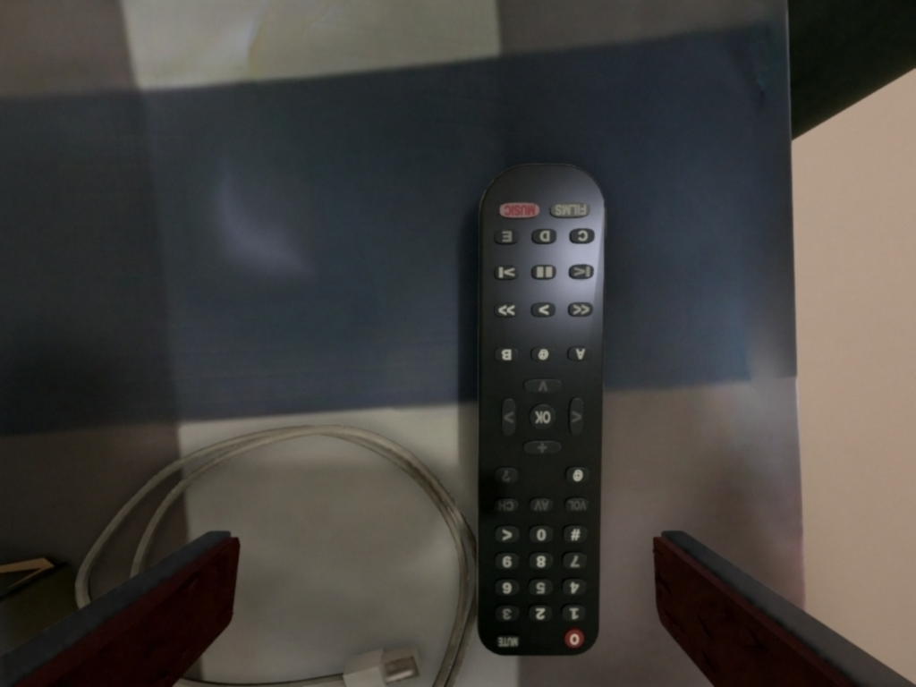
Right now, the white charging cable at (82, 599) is 21.5 cm from the gripper tips.
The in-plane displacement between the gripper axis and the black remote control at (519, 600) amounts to 2.9 cm to the right and 5.5 cm down.
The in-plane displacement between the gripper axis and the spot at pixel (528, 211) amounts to 3.0 cm to the right and 10.6 cm up.
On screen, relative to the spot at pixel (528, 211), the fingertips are lower.
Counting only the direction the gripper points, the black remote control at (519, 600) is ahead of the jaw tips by 6.9 cm.
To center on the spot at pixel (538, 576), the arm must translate right.
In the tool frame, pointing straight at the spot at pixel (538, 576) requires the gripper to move down.
